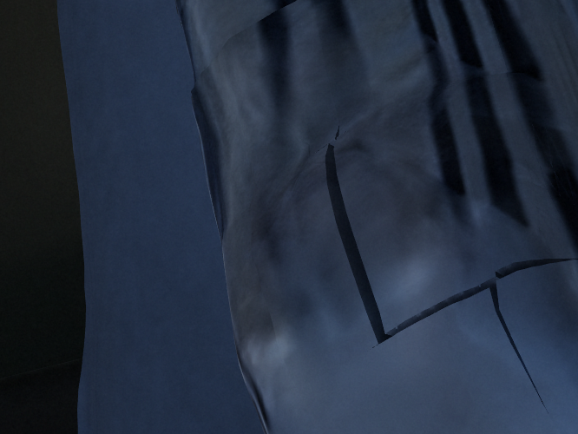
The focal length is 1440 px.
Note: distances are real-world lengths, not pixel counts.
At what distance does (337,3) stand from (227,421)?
24.3 cm

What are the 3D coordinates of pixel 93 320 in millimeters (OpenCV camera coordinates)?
(-107, 57, 792)

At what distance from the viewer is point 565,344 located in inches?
18.47

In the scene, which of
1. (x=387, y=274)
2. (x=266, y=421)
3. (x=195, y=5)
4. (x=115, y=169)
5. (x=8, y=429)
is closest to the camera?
(x=387, y=274)

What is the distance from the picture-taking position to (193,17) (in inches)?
23.60

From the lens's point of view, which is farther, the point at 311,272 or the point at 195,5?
the point at 195,5

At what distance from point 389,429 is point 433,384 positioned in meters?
0.03

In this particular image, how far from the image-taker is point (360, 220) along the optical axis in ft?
1.66

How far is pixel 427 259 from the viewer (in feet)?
1.60

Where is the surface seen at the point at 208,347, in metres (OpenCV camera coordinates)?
(-0.040, 0.066, 0.726)

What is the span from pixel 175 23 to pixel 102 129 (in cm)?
7.3

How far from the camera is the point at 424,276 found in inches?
19.17

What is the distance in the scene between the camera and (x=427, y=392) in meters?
0.49

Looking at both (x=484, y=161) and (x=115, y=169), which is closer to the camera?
(x=484, y=161)

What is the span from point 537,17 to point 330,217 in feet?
0.37

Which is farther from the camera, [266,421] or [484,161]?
[266,421]

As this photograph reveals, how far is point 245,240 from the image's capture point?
0.55 meters

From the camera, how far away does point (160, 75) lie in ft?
2.55

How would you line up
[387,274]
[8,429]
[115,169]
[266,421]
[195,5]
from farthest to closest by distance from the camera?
[8,429] > [115,169] > [195,5] > [266,421] > [387,274]

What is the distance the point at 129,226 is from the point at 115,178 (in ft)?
0.10

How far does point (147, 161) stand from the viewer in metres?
0.77

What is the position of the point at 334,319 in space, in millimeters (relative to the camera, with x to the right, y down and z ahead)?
(16, 36, 507)

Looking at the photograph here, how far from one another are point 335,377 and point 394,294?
0.126 ft
